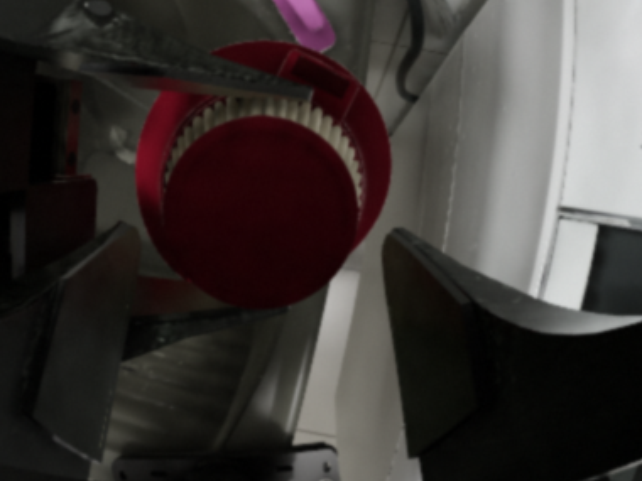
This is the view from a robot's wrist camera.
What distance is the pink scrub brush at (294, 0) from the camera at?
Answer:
36.5 centimetres
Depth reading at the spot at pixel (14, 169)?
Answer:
12.8 centimetres
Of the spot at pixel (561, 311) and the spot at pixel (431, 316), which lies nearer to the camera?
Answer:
the spot at pixel (561, 311)
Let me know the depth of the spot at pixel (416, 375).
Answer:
12.0 centimetres
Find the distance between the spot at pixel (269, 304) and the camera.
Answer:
13.3 centimetres
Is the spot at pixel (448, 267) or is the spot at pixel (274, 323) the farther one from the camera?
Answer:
the spot at pixel (274, 323)
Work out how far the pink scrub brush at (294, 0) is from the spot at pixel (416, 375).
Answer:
32.9 centimetres
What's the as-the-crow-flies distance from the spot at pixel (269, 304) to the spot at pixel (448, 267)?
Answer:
4.8 centimetres
